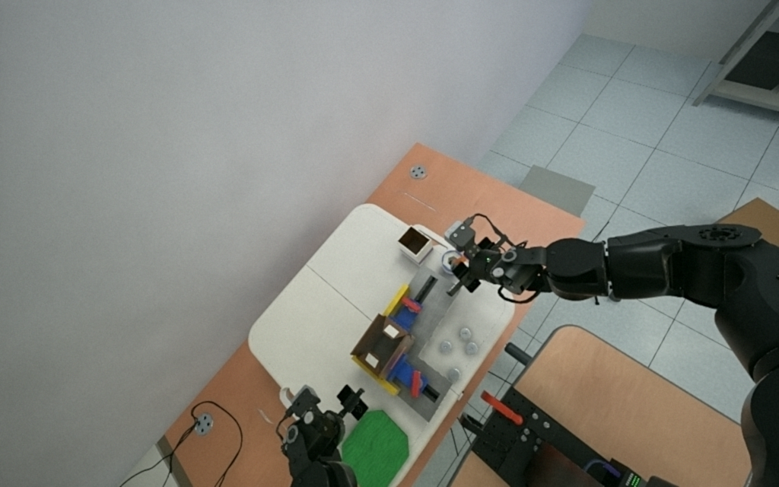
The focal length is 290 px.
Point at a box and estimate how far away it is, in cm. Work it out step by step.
Pixel: (388, 324)
Endpoints: (366, 367), (398, 325)
Size in pixels = sqrt((398 - 366)^2 + (367 - 325)^2) = 53 px
True size: about 9.9 cm
Depth = focal length * true size / size in pixels = 290 * 9.9 / 53 = 54.2 cm
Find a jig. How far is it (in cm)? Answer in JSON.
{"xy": [417, 319], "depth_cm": 63.9}
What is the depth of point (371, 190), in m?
1.14
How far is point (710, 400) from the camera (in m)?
1.23
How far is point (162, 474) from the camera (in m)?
0.90
